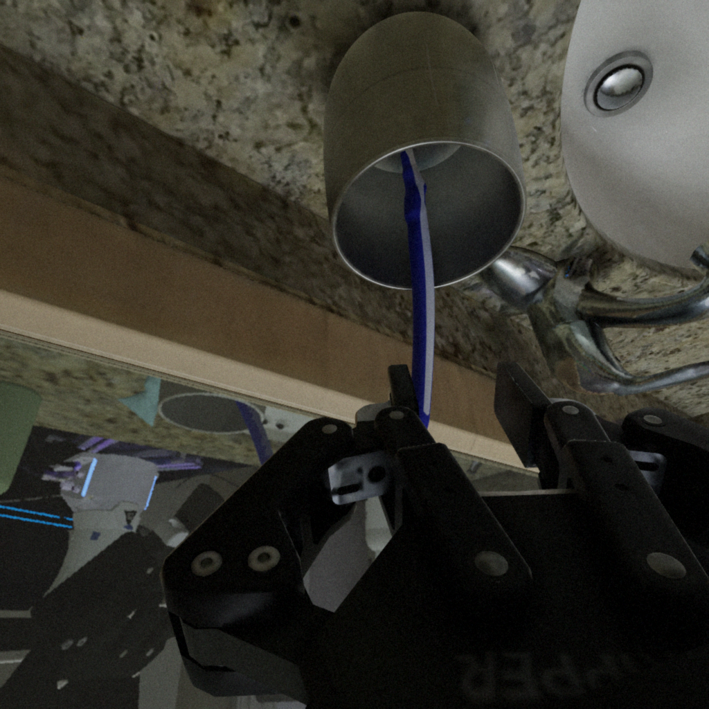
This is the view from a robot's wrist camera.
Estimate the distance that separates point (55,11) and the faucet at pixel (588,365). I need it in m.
0.368 m
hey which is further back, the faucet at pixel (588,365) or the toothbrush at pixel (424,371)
the faucet
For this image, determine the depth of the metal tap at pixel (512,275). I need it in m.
0.349 m
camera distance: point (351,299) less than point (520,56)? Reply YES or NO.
NO
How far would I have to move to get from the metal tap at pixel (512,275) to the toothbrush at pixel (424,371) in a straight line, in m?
0.189 m
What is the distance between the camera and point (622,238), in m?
0.408 m
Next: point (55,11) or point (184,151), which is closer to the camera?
point (55,11)
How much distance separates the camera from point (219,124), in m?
0.256 m
